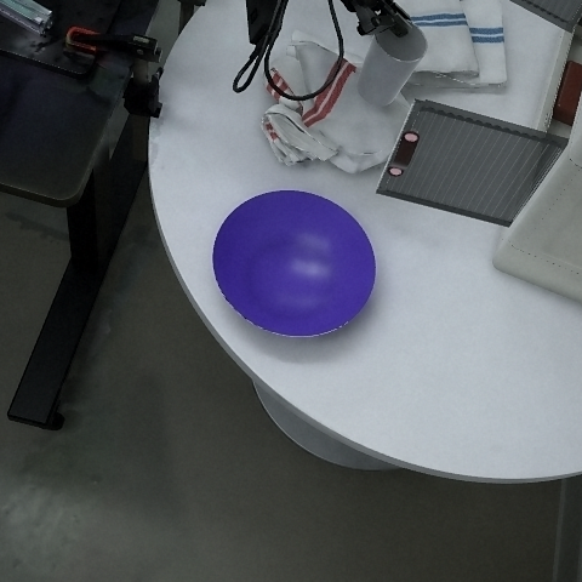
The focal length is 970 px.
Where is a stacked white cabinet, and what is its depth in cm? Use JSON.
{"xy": [555, 224], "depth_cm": 120.6}
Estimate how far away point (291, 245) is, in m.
1.254
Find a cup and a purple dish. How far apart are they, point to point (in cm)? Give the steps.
Cup: at (375, 86), depth ≈ 118.7 cm
Purple dish: at (304, 257), depth ≈ 125.2 cm
Offset in the image plane ≈ 22.7 cm
Depth offset = 125.2 - 118.7 = 6.5 cm
Total distance = √(offset in the image plane² + depth offset²) = √(22.7² + 6.5²) = 23.6 cm
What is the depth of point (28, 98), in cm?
114.3
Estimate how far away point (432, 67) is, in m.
1.385
